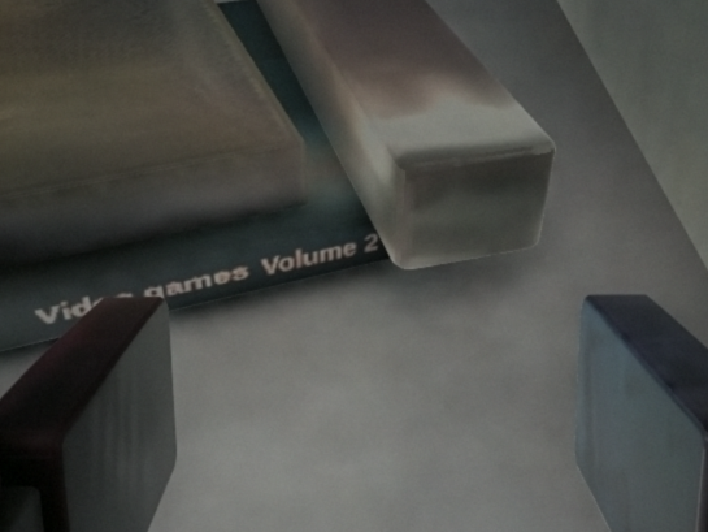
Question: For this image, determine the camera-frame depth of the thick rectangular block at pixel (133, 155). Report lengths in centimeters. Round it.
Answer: 18cm

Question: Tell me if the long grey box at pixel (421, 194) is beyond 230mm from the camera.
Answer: nope

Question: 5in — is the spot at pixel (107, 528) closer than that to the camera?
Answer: yep

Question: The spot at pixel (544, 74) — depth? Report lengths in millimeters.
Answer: 281mm

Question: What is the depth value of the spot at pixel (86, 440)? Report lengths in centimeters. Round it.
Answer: 7cm

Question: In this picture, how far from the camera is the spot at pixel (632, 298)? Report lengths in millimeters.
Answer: 92mm

